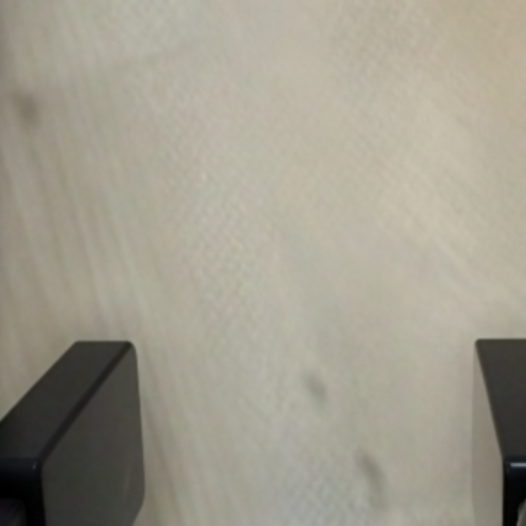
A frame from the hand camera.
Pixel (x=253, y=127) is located 5.2 centimeters from the end effector's fingertips.
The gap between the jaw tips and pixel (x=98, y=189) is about 5.6 centimeters.
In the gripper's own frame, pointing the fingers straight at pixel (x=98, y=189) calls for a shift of 3.5 centimeters left and 2.2 centimeters up.
